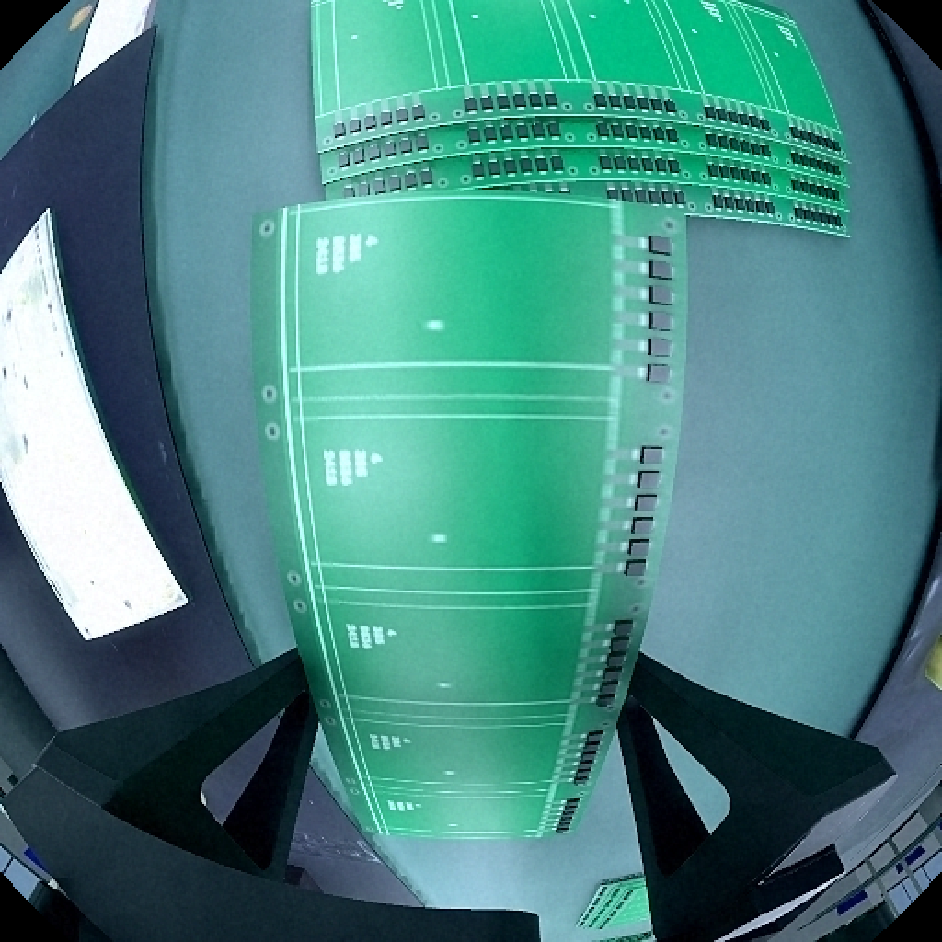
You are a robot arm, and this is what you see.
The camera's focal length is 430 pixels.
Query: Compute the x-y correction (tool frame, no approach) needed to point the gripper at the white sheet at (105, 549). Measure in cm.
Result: Left 15.8 centimeters / up 0.9 centimeters
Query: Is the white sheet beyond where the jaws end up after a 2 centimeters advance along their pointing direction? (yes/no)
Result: Yes
